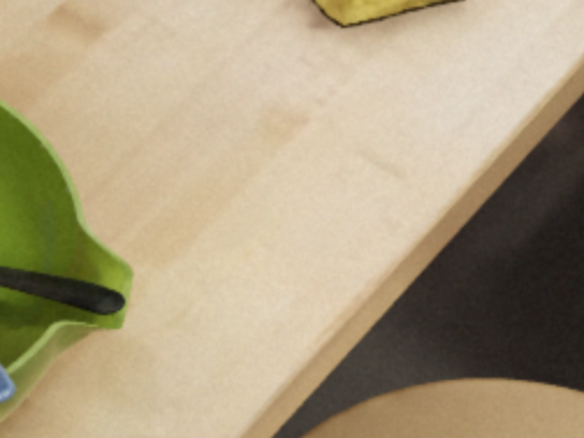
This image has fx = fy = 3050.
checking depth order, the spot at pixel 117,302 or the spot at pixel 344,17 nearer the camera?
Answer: spot at pixel 117,302
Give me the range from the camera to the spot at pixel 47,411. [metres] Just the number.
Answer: 1.30
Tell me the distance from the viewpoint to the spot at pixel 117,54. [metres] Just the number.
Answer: 1.43
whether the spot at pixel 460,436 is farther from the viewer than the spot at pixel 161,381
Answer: Yep.
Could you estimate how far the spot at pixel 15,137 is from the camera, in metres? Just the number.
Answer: 1.29
